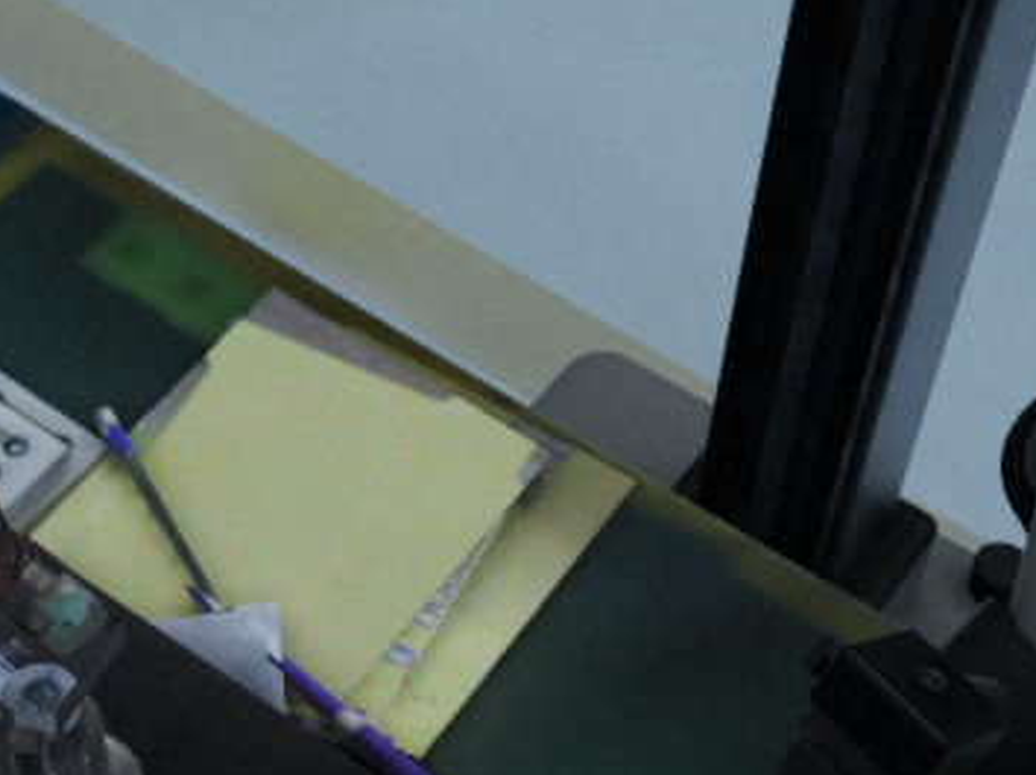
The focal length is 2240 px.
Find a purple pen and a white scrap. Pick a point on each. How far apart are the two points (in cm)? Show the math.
Purple pen: at (399, 764), depth: about 78.2 cm
White scrap: at (250, 674), depth: about 80.7 cm
Offset in the image plane: about 6.0 cm
Depth offset = 80.7 - 78.2 = 2.5 cm
Total distance = sqrt(offset in the image plane^2 + depth offset^2) = sqrt(6.0^2 + 2.5^2) = 6.5 cm
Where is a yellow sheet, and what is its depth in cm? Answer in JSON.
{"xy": [311, 454], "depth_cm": 87.1}
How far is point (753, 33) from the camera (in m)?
2.218
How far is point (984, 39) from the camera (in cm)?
106.2
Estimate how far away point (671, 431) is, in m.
1.624
